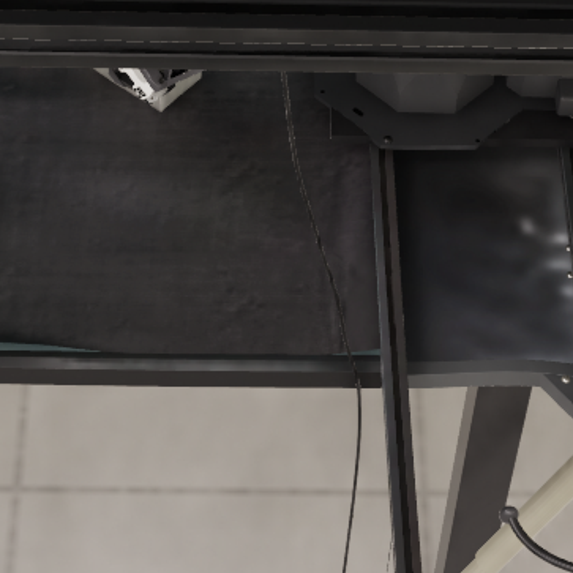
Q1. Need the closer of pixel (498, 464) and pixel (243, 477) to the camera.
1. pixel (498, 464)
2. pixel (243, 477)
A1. 1

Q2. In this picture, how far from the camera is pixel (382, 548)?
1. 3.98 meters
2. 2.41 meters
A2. 2

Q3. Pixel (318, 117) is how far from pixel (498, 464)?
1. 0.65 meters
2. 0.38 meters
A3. 2

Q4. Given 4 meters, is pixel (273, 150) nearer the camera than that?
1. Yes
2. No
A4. 1

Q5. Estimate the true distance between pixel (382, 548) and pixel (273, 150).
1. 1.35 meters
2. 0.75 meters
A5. 2

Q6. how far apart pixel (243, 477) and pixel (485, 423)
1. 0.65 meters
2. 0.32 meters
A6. 1

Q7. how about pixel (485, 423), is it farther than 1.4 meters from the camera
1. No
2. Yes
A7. 2

